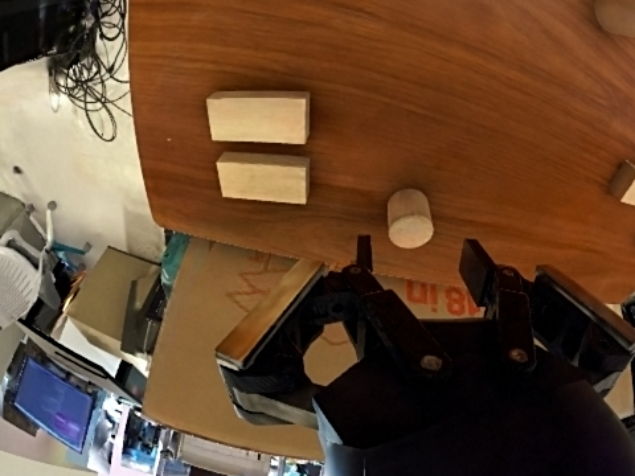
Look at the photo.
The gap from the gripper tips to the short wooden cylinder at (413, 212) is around 1.1 in.
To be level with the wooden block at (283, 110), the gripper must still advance 0.5 in.
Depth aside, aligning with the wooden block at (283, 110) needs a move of 2.9 in left and 3.0 in up.
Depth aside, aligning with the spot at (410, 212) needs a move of 0.0 in left and 0.6 in up.
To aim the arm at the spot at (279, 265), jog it 4.3 in left and 2.4 in down.
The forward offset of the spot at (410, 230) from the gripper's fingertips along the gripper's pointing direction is 1.0 in.
